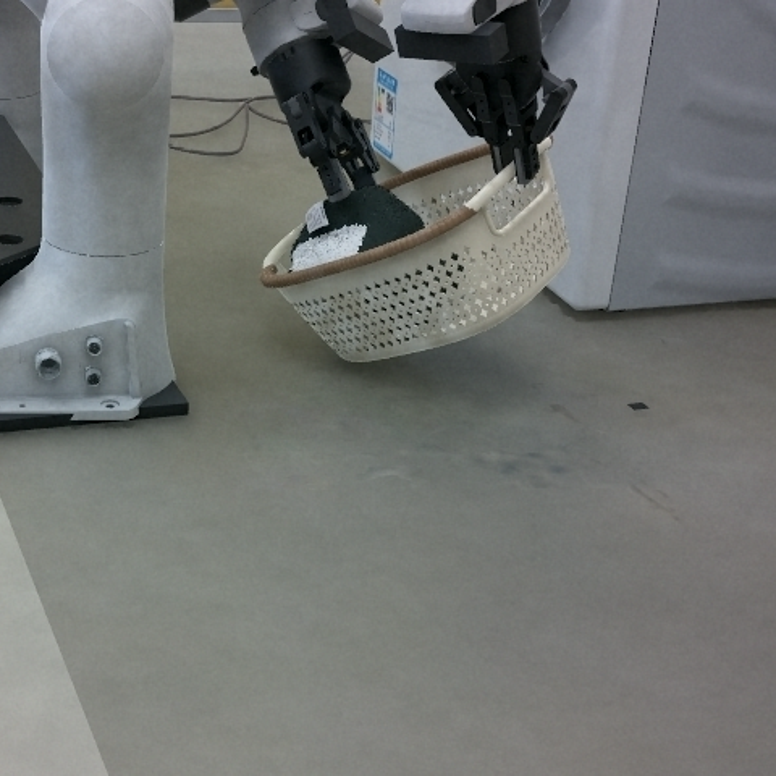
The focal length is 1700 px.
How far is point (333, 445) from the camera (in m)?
1.509
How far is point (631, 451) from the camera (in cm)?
152.6
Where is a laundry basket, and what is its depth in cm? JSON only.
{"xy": [539, 230], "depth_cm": 153.7}
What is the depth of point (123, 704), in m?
1.146
